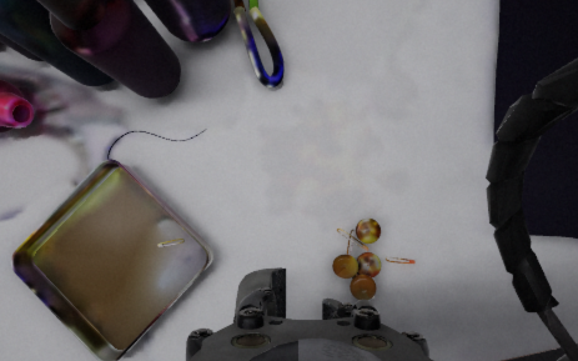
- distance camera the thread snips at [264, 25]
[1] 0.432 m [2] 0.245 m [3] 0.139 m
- [2] 0.245 m
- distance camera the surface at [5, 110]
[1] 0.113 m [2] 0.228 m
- [2] 0.228 m
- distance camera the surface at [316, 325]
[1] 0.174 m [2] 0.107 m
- [2] 0.107 m
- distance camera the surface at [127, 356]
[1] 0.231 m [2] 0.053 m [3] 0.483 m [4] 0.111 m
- [1] 0.231 m
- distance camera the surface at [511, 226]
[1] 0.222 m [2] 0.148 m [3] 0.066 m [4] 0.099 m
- [3] 0.066 m
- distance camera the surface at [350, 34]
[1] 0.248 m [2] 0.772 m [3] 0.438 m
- [1] 0.248 m
